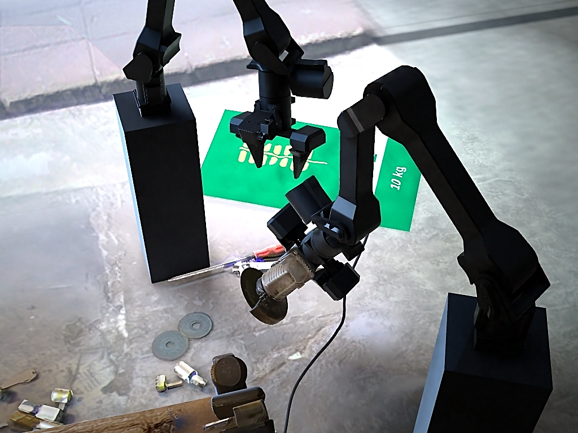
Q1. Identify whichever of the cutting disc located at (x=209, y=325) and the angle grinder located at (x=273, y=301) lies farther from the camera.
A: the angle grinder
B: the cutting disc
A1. B

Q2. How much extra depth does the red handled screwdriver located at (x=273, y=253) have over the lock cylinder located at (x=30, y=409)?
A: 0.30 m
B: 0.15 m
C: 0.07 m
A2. A

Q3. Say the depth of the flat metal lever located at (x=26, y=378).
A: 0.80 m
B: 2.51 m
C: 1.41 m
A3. C

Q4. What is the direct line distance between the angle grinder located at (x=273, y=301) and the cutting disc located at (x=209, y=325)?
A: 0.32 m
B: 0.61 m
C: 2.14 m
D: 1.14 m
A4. A

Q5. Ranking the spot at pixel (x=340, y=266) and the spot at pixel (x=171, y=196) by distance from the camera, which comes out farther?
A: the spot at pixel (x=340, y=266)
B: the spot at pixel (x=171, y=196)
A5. B

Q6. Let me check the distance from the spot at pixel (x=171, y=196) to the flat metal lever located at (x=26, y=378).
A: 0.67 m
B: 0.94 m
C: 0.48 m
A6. C

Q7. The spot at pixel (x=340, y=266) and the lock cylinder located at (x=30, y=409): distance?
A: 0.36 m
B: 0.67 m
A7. B

